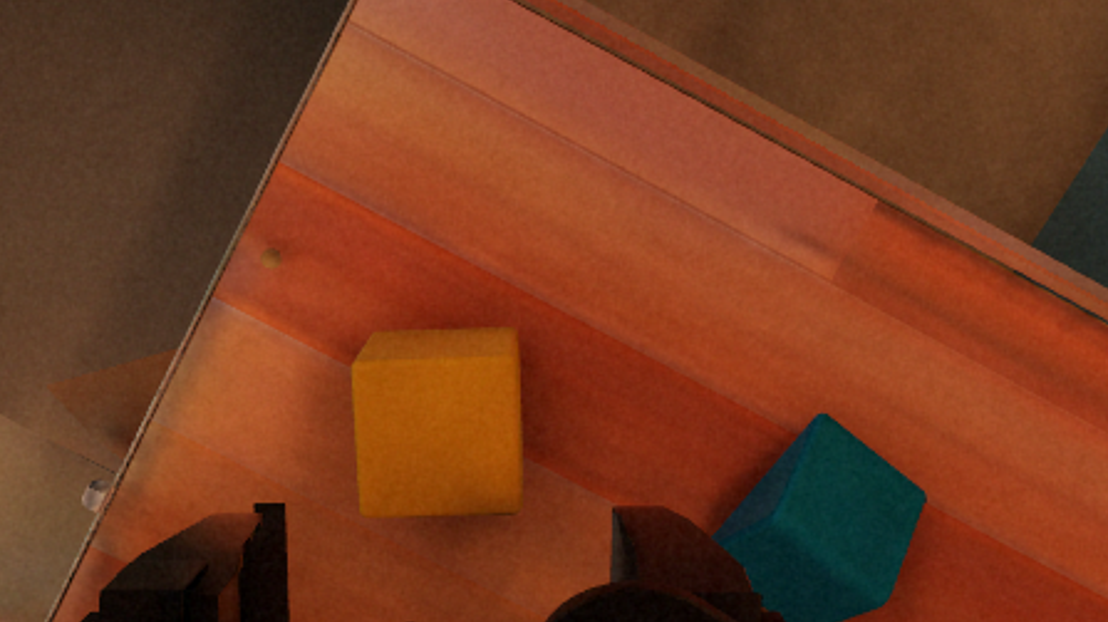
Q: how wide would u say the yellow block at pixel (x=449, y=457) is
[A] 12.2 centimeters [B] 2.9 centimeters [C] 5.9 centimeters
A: [B]
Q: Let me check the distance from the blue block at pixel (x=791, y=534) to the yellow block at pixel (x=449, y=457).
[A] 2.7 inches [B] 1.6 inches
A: [A]
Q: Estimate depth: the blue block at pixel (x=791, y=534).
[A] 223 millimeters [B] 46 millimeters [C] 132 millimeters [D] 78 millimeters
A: [A]
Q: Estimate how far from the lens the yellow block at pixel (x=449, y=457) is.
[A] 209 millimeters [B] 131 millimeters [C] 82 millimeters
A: [A]
